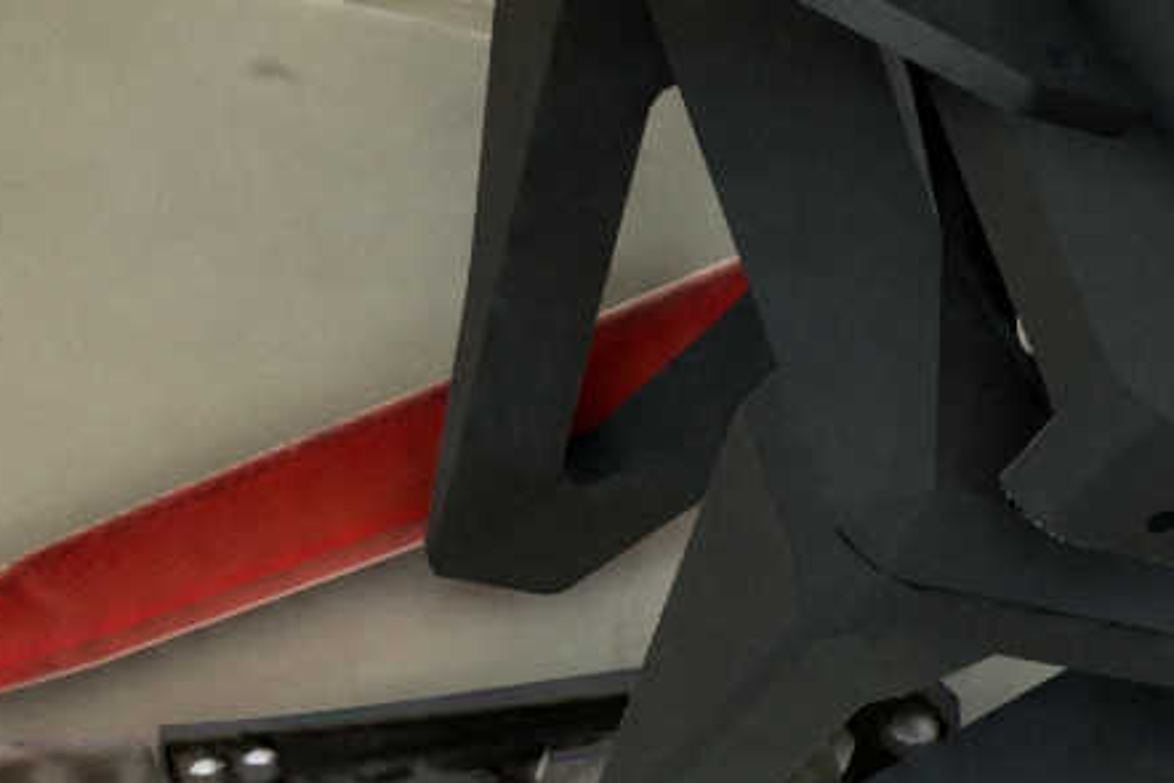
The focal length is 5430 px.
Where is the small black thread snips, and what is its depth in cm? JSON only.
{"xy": [302, 768], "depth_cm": 46.5}
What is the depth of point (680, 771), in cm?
41.9
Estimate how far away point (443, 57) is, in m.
0.53
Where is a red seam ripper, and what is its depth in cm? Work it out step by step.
Pixel: (328, 518)
Opposite edges: (61, 538), (111, 660)
Apparent span = √((111 − 61)² + (660 − 538)²) = 132 px
True span ≈ 1.1 cm
Distance = focal length × true span ÷ apparent span = 5430 × 1.1 ÷ 132 = 45.3 cm
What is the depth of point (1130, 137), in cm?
38.3
